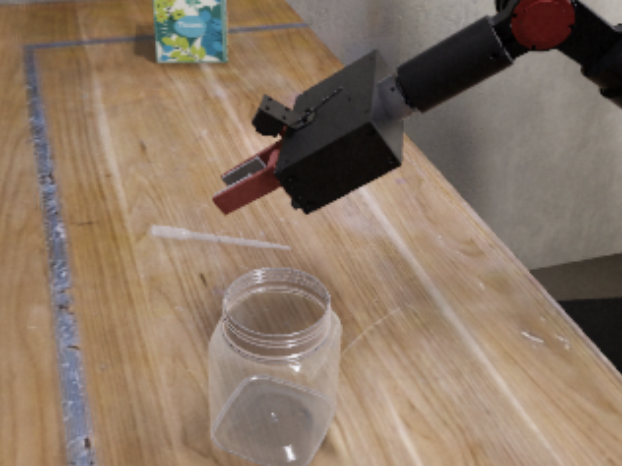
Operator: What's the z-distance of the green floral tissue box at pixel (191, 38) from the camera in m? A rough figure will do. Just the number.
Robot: 1.25
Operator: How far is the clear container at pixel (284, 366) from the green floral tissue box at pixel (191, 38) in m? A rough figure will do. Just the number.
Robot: 0.79
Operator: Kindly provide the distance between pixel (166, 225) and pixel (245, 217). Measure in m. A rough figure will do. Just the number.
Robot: 0.09
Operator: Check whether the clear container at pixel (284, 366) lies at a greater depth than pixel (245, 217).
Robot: no
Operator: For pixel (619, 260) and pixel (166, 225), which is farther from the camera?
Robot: pixel (619, 260)
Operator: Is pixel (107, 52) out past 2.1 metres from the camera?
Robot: no
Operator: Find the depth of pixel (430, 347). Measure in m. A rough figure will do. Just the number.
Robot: 0.76
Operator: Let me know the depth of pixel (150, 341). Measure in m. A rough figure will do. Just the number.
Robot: 0.76
